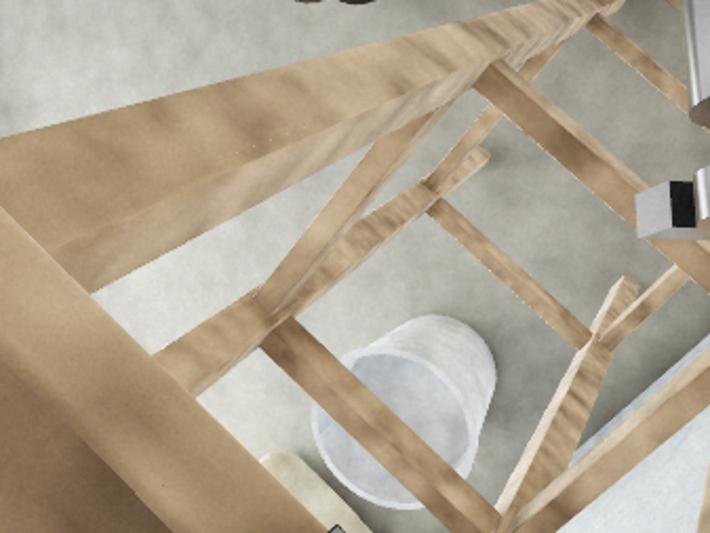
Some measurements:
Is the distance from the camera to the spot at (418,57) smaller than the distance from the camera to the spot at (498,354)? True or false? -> true
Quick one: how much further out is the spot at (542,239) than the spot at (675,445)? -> ~0.37 m
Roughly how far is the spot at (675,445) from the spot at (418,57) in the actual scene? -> ~0.92 m
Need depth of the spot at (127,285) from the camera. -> ~1.94 m
